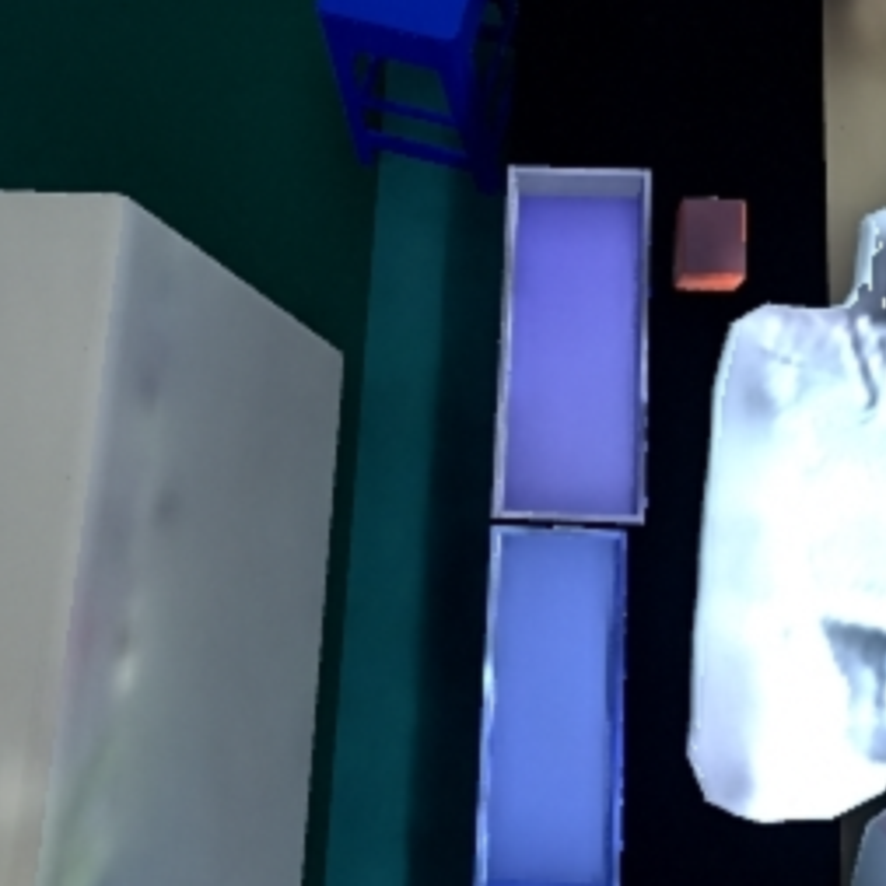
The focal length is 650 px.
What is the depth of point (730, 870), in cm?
75.4
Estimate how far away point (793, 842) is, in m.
0.757
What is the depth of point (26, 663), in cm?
78.2
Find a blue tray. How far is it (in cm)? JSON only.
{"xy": [572, 628], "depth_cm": 79.0}
